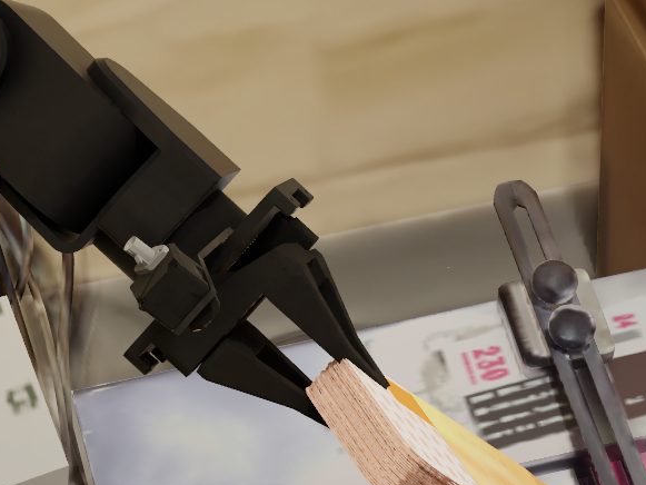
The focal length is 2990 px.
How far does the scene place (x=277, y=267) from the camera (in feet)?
4.284

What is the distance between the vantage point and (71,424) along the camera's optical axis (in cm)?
275.0

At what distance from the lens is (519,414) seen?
1.659 m

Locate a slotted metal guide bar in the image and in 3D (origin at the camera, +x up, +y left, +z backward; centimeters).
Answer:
(540,304), at (-3.5, -12.2, -168.1)

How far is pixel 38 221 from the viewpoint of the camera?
132.9 cm

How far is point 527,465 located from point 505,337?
82mm

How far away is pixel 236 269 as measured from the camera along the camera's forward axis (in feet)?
4.509

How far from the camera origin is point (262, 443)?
64.71 inches

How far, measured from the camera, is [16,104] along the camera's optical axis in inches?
52.15

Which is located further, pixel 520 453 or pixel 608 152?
pixel 608 152

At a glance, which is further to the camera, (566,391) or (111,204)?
(566,391)

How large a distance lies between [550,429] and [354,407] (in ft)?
1.217

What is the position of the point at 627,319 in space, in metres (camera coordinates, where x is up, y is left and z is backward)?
(-0.044, -0.172, -1.696)

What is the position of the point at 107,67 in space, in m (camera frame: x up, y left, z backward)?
(0.078, 0.096, -1.329)

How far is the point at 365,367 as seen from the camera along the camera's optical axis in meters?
1.325

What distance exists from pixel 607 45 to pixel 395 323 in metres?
1.125
